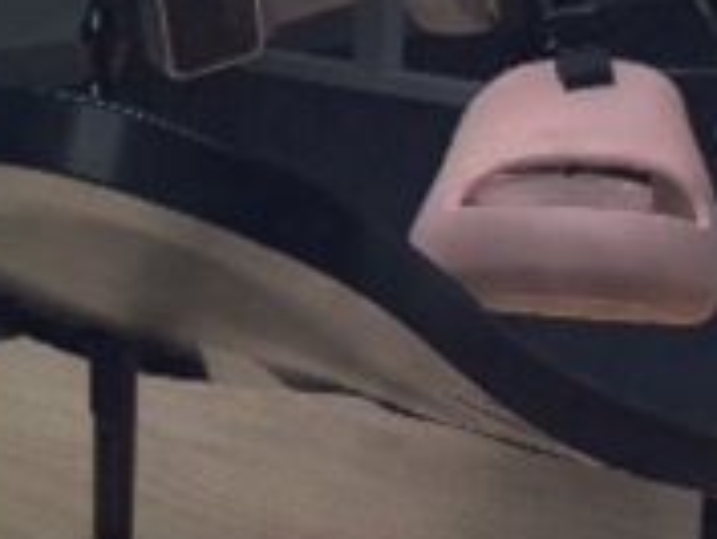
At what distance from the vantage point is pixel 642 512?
115.5 cm

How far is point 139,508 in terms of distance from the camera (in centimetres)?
113.6

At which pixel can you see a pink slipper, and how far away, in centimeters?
(585, 245), 95.6 centimeters

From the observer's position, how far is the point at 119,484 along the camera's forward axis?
1.019 metres

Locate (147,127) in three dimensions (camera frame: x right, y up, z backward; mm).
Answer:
(-47, 32, -665)

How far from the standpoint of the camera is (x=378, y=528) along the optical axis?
1122mm

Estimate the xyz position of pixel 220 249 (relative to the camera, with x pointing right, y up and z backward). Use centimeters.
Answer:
(-3.4, 0.5, -73.0)

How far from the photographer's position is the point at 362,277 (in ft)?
2.251

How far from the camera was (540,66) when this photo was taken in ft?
3.500

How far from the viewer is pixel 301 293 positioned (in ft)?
2.452

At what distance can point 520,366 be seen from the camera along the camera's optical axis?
75.2 centimetres
